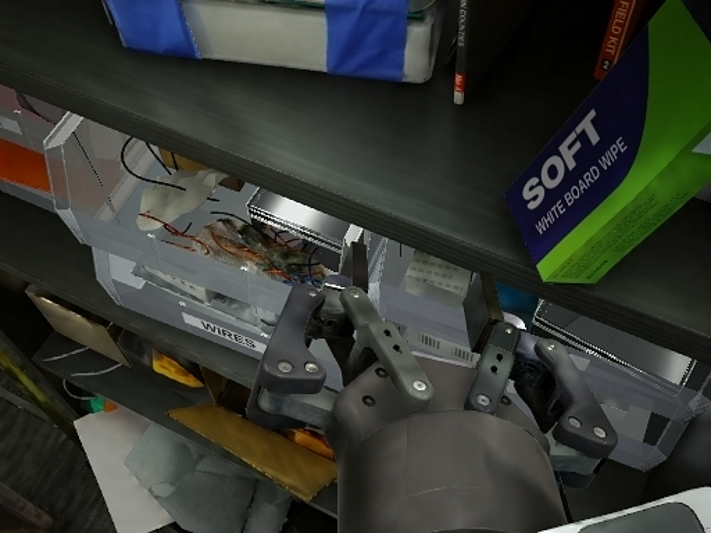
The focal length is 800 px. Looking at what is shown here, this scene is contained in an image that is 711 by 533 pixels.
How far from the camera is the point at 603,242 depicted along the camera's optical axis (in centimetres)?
37.6

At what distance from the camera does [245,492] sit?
1.349 metres

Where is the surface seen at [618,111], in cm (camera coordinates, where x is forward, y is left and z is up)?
(35.8, -11.7, 6.9)

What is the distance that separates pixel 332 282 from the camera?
0.341 m

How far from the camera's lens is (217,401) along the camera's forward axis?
1.097 m

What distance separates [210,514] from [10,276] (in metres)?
0.503

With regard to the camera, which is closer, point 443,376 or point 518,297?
point 443,376

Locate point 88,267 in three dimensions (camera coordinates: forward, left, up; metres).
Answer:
(0.888, 0.296, -0.001)

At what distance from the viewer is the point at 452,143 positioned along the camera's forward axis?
466mm

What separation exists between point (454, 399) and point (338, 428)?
0.149 feet

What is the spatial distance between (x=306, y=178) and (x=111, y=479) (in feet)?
3.558

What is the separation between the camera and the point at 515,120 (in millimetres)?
473

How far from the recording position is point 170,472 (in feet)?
4.494

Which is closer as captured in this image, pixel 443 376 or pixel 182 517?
pixel 443 376

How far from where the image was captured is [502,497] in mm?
230

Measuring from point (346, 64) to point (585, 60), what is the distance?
14.8 cm

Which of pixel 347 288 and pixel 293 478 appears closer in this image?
pixel 347 288
